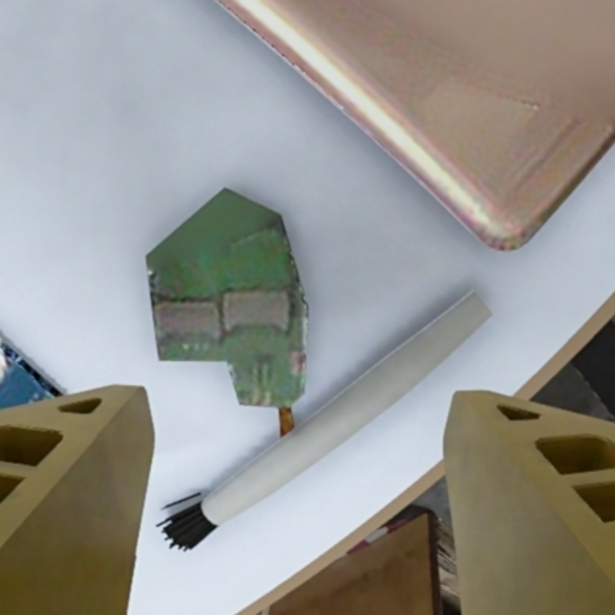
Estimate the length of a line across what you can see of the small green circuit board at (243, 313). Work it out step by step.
Actual size ≈ 3.9 cm
Edges: (154, 325), (307, 305)
Size in the image = √((307 − 154)² + (325 − 305)²) = 154 px
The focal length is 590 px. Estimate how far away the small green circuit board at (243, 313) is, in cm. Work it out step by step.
Distance from the camera = focal length × actual size ÷ size in the image = 590 × 3.9 ÷ 154 = 14.9 cm
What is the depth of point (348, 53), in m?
0.124
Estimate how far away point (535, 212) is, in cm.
13.2
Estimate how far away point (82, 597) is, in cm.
6.1
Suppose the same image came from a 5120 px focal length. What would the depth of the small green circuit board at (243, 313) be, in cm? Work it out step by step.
Distance from the camera = focal length × actual size ÷ size in the image = 5120 × 3.9 ÷ 154 = 129.7 cm
